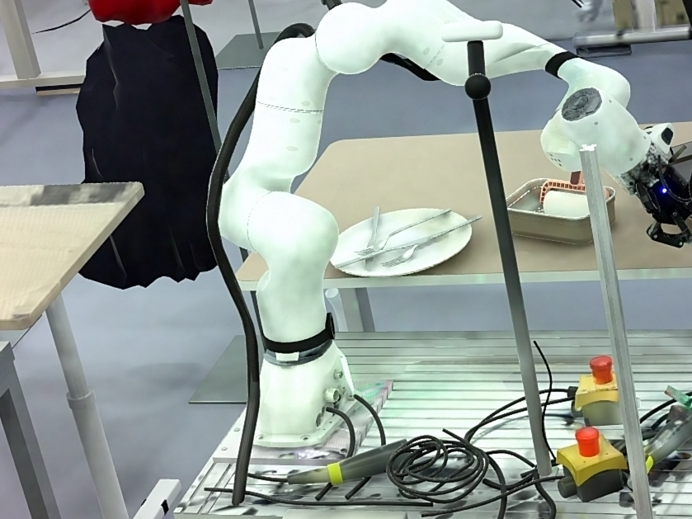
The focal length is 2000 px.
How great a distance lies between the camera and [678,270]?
130.57 inches

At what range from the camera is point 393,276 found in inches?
137.40

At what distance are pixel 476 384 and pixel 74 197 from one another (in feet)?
4.336

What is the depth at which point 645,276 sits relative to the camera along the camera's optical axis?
131.51 inches

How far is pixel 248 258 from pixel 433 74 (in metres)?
0.630

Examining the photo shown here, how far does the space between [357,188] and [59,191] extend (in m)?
0.863

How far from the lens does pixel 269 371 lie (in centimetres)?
331.8

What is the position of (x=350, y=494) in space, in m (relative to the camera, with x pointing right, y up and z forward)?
(0.008, -0.368, 3.133)

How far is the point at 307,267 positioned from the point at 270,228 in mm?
84

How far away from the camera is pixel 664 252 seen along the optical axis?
3370 millimetres

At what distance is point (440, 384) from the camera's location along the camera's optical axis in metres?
3.414

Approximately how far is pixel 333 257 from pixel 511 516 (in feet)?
2.383

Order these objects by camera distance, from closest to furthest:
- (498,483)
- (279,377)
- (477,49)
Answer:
(477,49) → (498,483) → (279,377)

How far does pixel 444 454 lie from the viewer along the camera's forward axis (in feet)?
10.234

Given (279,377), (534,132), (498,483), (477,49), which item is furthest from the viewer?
(534,132)

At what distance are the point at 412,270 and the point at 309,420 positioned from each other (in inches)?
13.51

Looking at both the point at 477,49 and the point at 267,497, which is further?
the point at 267,497

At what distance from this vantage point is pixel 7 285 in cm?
403.7

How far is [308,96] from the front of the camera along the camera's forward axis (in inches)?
125.33

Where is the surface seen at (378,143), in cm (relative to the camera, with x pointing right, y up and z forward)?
(6.6, 23.3, 403.4)

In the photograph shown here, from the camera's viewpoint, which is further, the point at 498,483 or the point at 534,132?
the point at 534,132

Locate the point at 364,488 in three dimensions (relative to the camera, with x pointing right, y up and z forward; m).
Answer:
(0.029, -0.361, 3.157)

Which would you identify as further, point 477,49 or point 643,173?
point 643,173
